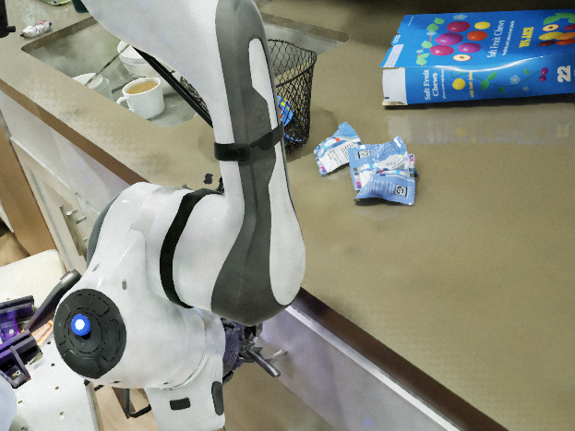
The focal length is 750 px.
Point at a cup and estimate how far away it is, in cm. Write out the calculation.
Location: (147, 105)
Edge pixels: (127, 84), (164, 105)
Size in the image = √((164 − 127)² + (105 − 84)²) = 43 px
True size ≈ 9.8 cm
Depth = focal length × true size / size in the image = 750 × 9.8 / 43 = 170.9 cm
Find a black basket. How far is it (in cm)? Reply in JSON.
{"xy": [291, 125], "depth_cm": 106.0}
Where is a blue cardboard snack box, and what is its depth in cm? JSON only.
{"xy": [465, 68], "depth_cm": 96.3}
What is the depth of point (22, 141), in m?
1.761
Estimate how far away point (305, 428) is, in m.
0.997
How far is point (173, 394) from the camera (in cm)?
69.3
